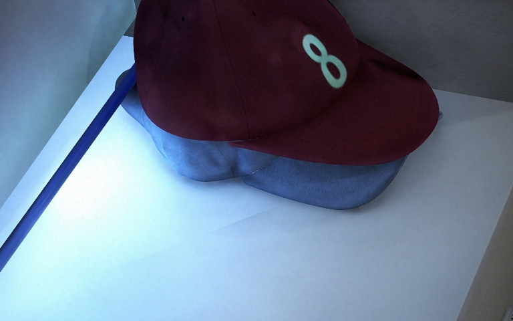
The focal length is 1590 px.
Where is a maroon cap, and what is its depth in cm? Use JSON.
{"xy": [190, 93], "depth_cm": 133.5}
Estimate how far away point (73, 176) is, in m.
1.436
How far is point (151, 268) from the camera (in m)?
1.339
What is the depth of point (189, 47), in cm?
132.9
